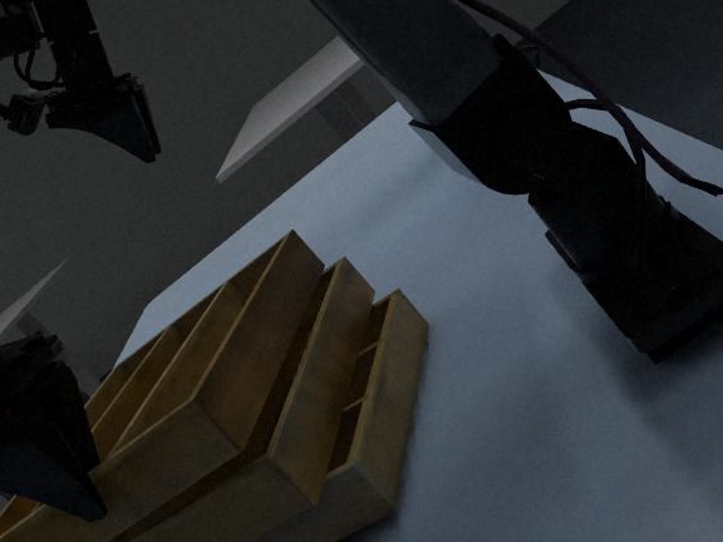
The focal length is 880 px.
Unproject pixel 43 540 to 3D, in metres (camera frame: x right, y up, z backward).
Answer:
(-0.188, -0.159, -0.527)

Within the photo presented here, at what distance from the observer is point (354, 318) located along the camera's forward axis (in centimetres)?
66.2

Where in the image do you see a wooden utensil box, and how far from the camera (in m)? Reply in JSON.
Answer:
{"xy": [236, 335], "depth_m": 0.542}

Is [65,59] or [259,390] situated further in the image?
[65,59]

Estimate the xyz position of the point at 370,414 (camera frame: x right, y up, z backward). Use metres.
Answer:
(0.006, -0.090, -0.551)

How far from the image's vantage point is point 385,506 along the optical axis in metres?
0.514

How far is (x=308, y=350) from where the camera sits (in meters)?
0.586

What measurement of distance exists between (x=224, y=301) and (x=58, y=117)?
17.32 inches

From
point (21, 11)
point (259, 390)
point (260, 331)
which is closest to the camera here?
point (259, 390)

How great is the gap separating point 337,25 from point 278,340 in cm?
21.3

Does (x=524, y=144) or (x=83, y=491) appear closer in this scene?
(x=524, y=144)

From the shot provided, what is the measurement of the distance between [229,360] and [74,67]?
620 mm

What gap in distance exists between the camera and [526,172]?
466 mm

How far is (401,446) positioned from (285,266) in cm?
16.7

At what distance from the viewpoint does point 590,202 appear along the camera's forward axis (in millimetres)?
487

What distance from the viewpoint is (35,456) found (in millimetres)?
474

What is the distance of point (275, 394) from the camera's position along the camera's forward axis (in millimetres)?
651

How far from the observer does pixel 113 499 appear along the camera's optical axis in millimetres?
508
